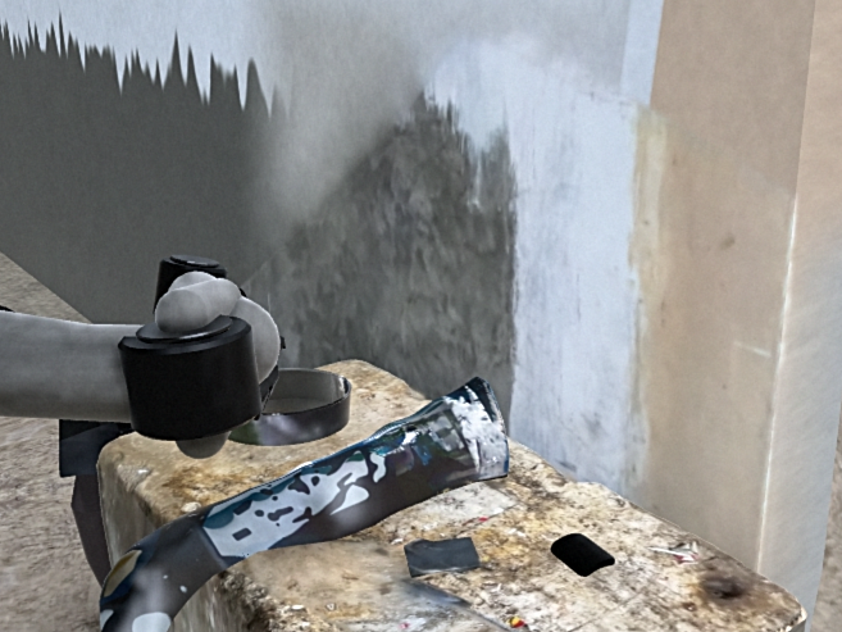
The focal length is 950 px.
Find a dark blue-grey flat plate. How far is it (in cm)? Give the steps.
Position in the image: (454, 558)
Edges: (406, 559), (476, 550)
Size in pixels = sqrt((476 - 406)^2 + (559 - 550)^2) = 71 px
True size ≈ 7.2 cm
Distance = focal length * true size / size in pixels = 950 * 7.2 / 71 = 96.3 cm
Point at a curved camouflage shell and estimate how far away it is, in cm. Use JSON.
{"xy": [358, 500], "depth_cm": 100.8}
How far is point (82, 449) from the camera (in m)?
1.48
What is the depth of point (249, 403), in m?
0.63
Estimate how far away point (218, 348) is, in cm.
60.4
